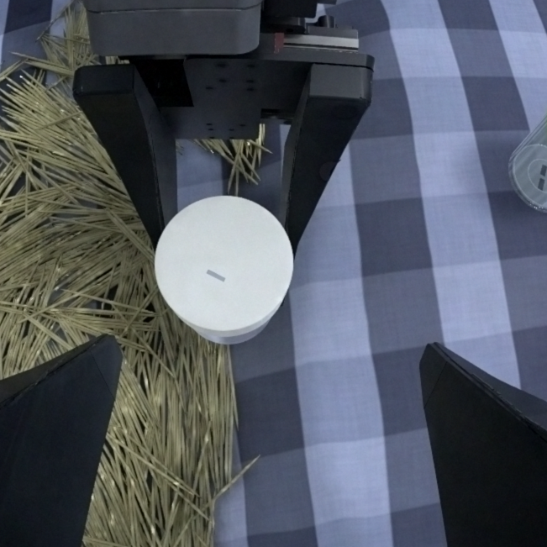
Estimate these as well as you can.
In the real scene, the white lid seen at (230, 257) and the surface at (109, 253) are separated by 13.6 centimeters, point to point.
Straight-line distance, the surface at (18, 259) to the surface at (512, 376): 29.0 centimeters.
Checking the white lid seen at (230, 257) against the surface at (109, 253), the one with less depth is the white lid seen at (230, 257).
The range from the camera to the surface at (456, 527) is 11.3 centimeters.
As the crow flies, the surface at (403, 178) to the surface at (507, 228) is 6.6 centimeters.
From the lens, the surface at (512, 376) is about 26.9 centimeters away.
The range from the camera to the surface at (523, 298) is 28.0 centimeters.
